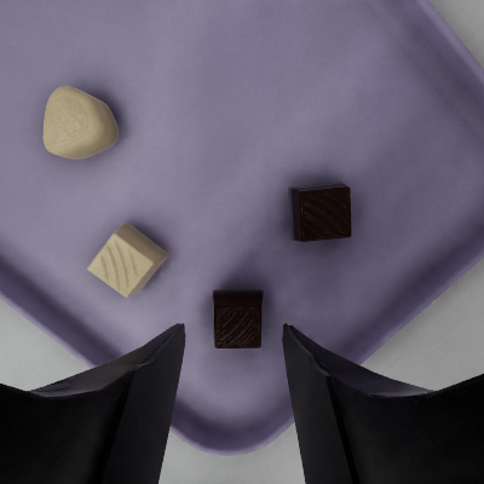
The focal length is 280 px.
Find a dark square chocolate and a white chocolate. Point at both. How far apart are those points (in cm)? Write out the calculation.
Dark square chocolate: at (245, 317), depth ≈ 13.5 cm
White chocolate: at (97, 127), depth ≈ 11.8 cm
Gap in the image plane ≈ 10.4 cm
Depth gap = 13.5 - 11.8 = 1.7 cm
Total distance = sqrt(gap in the image plane^2 + depth gap^2) = sqrt(10.4^2 + 1.7^2) = 10.5 cm
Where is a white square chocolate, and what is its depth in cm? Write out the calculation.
Position in the image: (131, 261)
Opposite edges: (109, 285), (146, 237)
Apparent size = sqrt((146 - 109)^2 + (285 - 237)^2) = 61 px
Physical size ≈ 2.8 cm
Depth = focal length * physical size / apparent size = 280 * 2.8 / 61 = 12.9 cm
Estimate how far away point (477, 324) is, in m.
0.156
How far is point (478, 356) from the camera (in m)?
0.160
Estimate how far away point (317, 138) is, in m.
0.134
